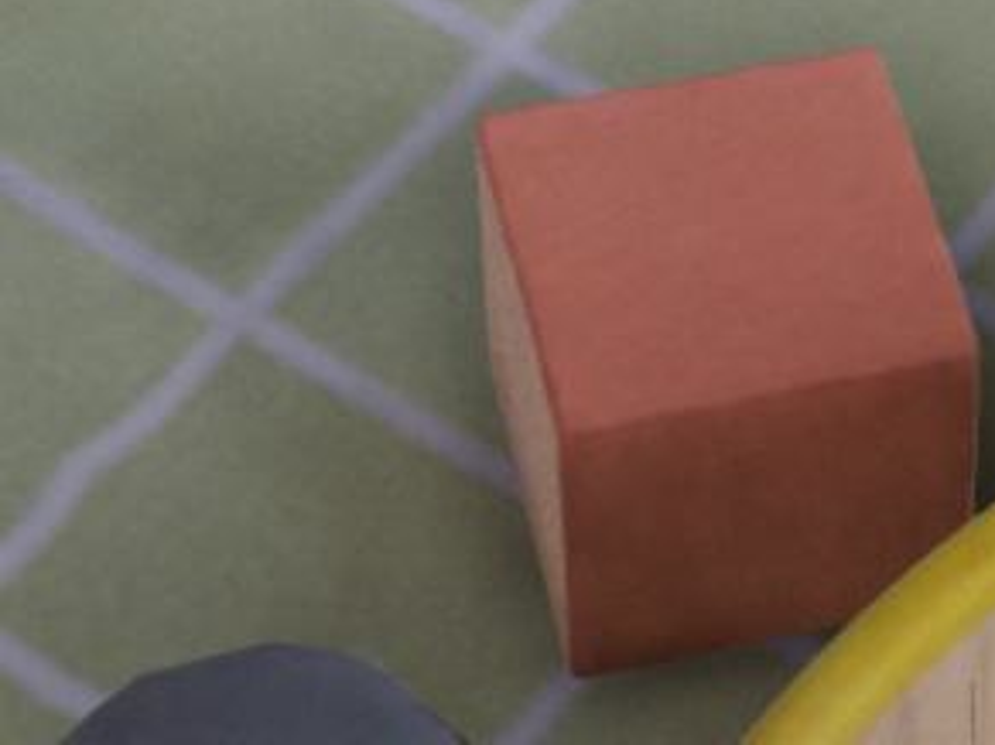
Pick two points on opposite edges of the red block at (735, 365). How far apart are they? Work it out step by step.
Real size ≈ 4.8 cm
Endpoints: (677, 82), (792, 635)
Size in pixels = √((792 − 677)² + (635 − 82)²) = 565 px
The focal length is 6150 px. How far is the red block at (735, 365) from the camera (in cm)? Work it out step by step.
Distance = focal length × real size / size in pixels = 6150 × 4.8 / 565 = 52.2 cm
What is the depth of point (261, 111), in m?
0.56
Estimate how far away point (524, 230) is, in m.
0.51
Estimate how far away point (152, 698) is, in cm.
30.7
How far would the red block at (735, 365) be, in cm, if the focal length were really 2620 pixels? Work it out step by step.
Distance = focal length × real size / size in pixels = 2620 × 4.8 / 565 = 22.3 cm
